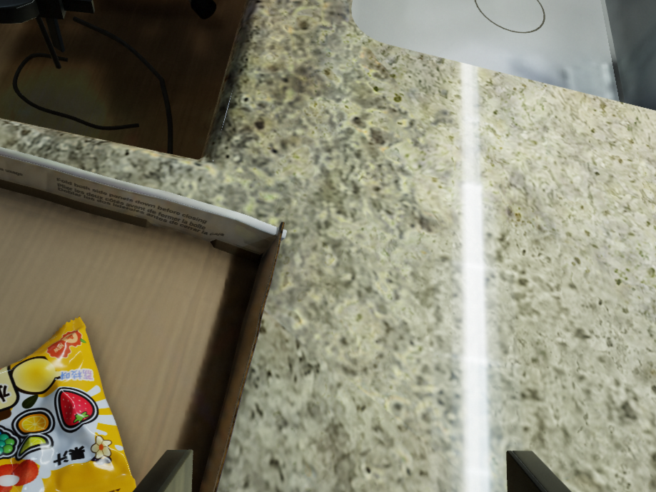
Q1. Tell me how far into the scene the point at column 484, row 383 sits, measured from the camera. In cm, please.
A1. 38.3

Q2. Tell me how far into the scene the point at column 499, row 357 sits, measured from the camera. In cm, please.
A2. 39.5

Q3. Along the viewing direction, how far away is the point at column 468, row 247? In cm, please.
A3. 43.4

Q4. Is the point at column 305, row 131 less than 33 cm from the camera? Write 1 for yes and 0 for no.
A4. 0

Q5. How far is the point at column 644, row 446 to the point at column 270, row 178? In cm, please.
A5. 31.9

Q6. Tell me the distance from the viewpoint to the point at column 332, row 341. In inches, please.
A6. 14.8

